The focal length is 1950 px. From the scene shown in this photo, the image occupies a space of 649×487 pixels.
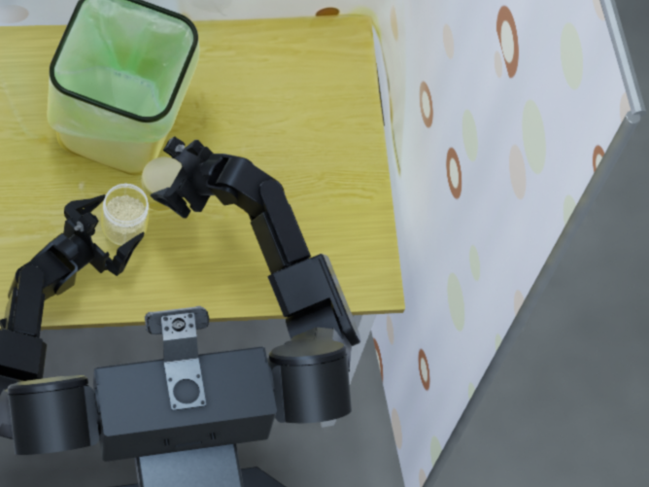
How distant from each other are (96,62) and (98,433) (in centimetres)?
90.4

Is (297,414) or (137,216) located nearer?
(297,414)

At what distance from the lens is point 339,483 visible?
13.978 ft

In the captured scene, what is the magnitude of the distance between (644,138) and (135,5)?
1.659 meters

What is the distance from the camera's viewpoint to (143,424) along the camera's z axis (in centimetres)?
290.3

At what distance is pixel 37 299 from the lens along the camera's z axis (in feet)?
11.168

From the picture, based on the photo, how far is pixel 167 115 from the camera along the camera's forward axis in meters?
3.450

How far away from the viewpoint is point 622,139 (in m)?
2.568

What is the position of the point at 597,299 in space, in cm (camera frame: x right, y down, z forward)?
(63.5, 13.1, 452.8)

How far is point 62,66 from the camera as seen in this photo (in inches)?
136.77

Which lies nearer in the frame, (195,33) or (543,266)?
(543,266)

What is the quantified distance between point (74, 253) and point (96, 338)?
866 mm

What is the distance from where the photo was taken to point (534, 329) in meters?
4.476

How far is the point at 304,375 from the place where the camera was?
2.963 m

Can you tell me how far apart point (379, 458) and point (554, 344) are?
1.643ft

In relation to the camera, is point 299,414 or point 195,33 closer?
point 299,414

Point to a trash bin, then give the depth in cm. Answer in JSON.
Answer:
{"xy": [131, 82], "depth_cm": 364.0}

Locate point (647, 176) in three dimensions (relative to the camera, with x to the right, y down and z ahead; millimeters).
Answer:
(777, -161, 4685)
